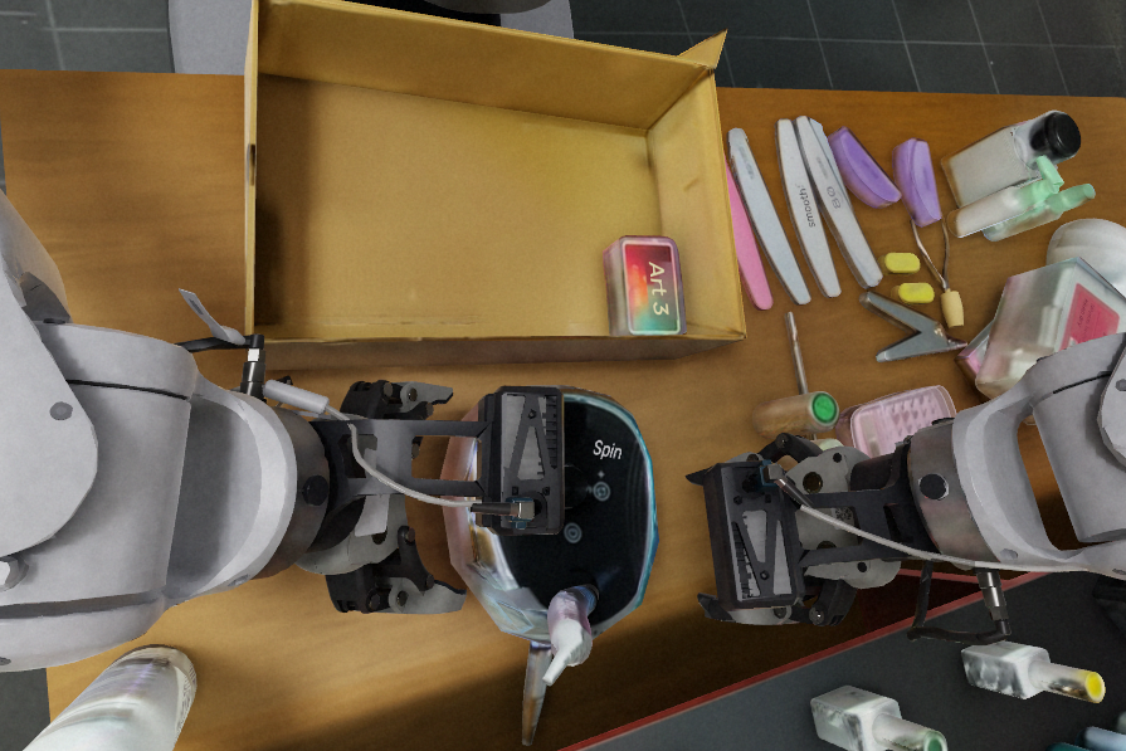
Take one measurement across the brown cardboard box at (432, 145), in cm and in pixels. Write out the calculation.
Real size ≈ 35.9 cm
Edge pixels: (245, 151), (721, 138)
Size in pixels = sqrt((721 - 245)^2 + (151 - 138)^2) = 476 px
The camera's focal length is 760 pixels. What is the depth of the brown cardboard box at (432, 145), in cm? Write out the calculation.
Depth = focal length * real size / size in pixels = 760 * 35.9 / 476 = 57.3 cm
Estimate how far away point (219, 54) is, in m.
1.03
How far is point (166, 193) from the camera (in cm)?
52.6
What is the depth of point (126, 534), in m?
0.24
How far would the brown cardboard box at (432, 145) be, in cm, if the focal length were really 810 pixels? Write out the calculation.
Depth = focal length * real size / size in pixels = 810 * 35.9 / 476 = 61.1 cm
